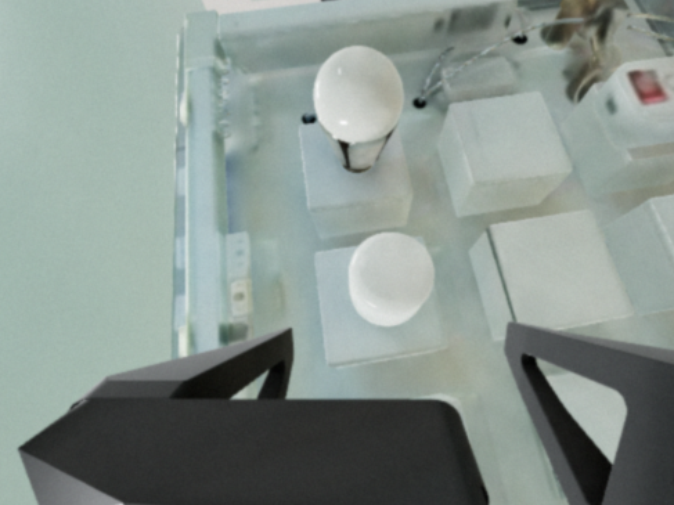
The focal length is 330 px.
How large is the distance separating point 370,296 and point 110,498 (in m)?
0.13

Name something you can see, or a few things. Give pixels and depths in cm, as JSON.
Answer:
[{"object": "light bulb", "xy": [370, 98], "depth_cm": 19.6}]

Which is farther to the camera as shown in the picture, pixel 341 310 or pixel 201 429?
pixel 341 310

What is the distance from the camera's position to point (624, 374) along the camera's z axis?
0.232ft

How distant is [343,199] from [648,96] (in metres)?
0.25

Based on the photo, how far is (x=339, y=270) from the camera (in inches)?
10.03

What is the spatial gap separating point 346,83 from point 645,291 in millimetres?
299

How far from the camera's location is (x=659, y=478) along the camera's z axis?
62 millimetres

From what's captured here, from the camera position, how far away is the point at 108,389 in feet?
0.22

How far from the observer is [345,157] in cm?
25.0

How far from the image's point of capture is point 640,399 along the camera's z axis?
0.07 meters

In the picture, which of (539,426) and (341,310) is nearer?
(539,426)

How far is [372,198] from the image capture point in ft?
0.89

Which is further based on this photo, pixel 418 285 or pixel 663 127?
pixel 663 127

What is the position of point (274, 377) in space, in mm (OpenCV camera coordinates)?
(-22, 46, 126)

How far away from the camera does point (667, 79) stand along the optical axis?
23.7cm

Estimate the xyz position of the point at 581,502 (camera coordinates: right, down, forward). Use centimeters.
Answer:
(6.8, 6.9, 8.6)

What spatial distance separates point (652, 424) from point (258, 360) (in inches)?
3.81
